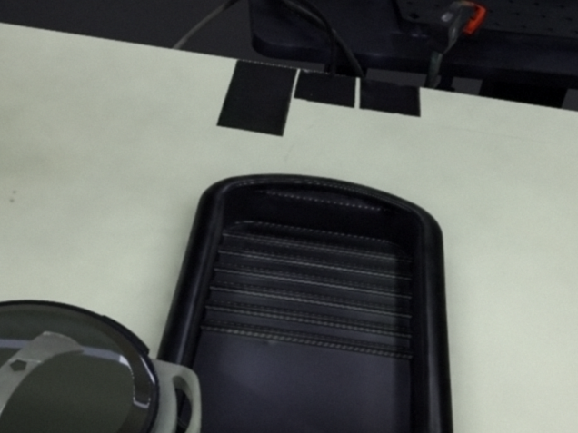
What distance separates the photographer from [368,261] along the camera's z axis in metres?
0.648

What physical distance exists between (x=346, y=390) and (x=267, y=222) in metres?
0.152

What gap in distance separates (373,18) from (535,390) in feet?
1.453

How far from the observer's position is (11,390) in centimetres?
40.1

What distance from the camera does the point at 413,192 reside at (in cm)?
72.1

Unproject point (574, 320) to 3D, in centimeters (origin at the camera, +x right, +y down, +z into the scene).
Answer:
(17.9, 6.5, 63.0)

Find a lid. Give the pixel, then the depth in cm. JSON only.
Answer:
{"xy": [9, 370], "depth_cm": 40.7}

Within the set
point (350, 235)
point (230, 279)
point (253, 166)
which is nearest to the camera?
point (230, 279)

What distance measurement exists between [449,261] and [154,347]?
0.681 feet

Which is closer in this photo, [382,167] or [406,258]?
[406,258]

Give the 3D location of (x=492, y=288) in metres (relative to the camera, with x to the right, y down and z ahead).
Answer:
(0.130, 0.046, 0.646)

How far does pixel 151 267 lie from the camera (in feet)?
2.045

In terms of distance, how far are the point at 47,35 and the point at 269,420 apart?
17.20 inches

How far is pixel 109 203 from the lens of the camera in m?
0.669

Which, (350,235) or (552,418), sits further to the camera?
(350,235)

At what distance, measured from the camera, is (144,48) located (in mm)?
840

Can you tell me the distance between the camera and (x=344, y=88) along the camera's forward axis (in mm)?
828

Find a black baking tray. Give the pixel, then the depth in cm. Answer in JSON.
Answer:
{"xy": [314, 341], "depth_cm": 58.2}

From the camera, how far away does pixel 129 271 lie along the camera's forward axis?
61.8 centimetres
